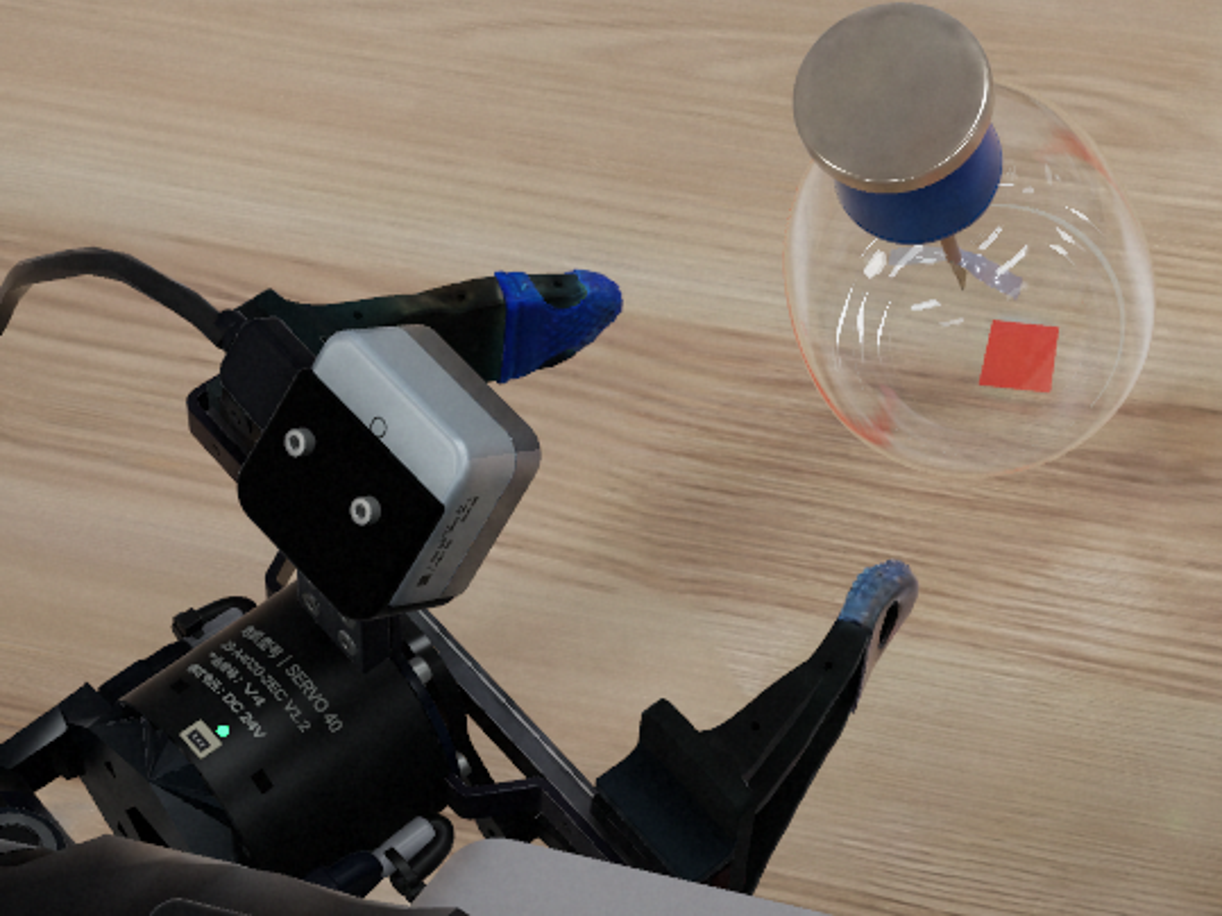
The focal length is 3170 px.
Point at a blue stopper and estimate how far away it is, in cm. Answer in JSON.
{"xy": [932, 91], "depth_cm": 73.2}
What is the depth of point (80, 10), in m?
0.986
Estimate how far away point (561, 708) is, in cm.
86.6
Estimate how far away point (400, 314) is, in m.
0.687
